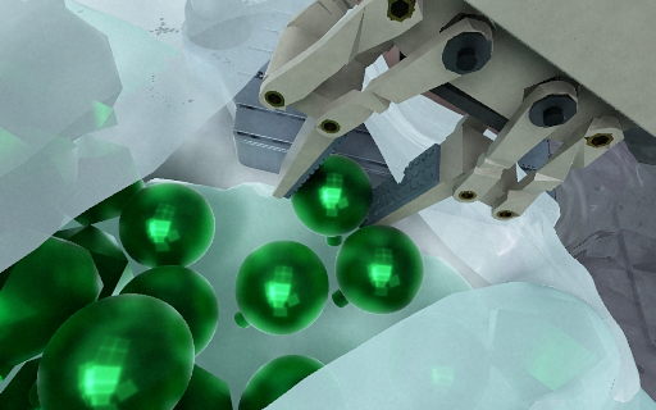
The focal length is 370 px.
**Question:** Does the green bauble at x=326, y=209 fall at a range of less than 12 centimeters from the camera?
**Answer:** no

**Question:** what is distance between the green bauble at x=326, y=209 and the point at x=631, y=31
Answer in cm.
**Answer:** 10.9 centimeters

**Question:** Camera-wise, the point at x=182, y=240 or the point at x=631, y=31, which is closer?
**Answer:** the point at x=631, y=31

